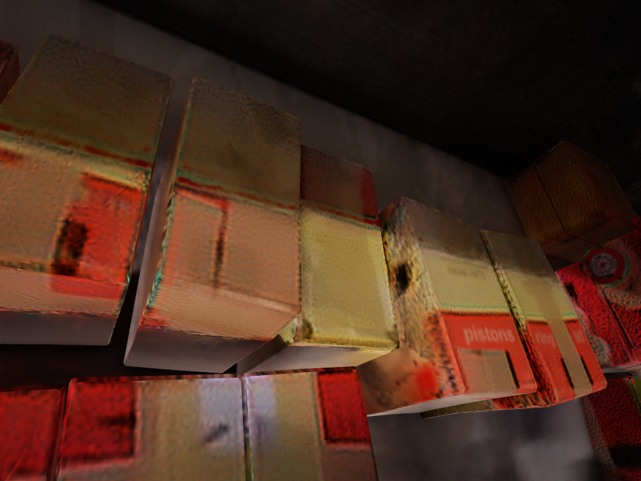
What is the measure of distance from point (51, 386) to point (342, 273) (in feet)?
0.453

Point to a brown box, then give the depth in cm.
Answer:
[528,190], 53.6 cm

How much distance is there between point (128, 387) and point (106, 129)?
0.111 metres

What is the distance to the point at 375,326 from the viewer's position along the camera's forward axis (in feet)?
0.680

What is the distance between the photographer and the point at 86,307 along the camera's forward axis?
163mm

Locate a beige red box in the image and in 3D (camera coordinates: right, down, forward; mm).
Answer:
[195, 313], at (-51, 30, 157)

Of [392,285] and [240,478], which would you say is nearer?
[240,478]

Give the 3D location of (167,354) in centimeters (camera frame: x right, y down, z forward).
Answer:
(-7.8, 5.8, 19.6)

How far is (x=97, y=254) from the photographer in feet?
0.474

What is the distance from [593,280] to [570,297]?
1.24 inches

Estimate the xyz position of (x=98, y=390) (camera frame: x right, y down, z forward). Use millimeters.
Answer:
(-70, 47, 122)

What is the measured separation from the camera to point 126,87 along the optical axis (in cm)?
18.4

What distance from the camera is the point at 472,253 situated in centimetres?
25.0

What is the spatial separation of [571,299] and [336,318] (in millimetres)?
383

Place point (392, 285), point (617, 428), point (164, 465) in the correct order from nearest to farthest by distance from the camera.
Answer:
point (164, 465) → point (392, 285) → point (617, 428)

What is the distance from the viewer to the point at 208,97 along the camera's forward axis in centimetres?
18.9

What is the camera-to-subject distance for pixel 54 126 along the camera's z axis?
15.9 centimetres

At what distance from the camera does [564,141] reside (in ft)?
1.649

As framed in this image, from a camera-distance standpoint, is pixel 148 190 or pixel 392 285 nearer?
pixel 148 190
